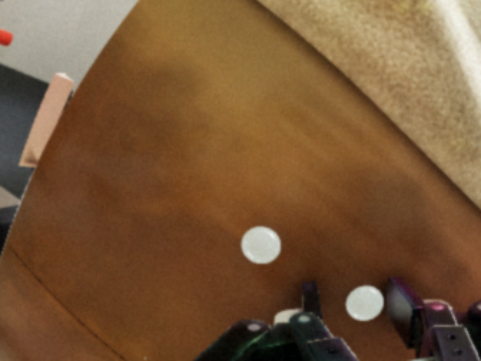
> fingertips to the spot at pixel (6, 225) under 30 inches?
Yep.
> fingertips to the spot at pixel (46, 255) under 3.1 inches?
Nope.
